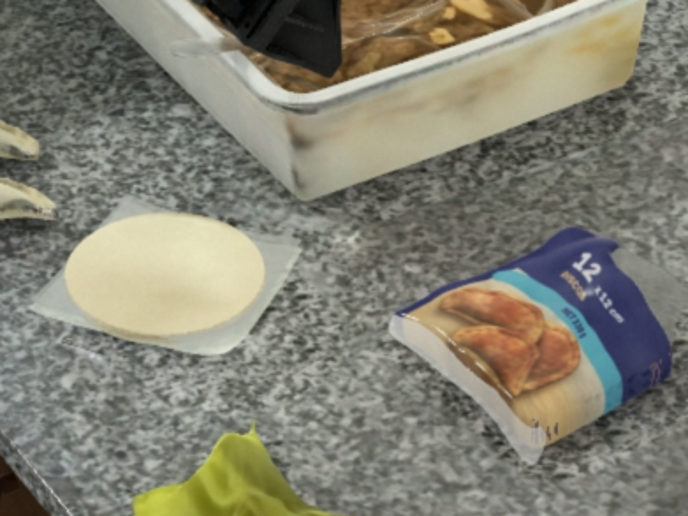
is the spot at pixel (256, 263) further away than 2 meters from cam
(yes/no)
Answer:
yes
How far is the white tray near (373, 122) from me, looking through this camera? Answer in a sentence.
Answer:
The depth of the white tray near (373, 122) is 2.66 meters.
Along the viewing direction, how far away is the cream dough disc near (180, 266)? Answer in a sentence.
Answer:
In this image, the depth of the cream dough disc near (180, 266) is roughly 2.61 meters.
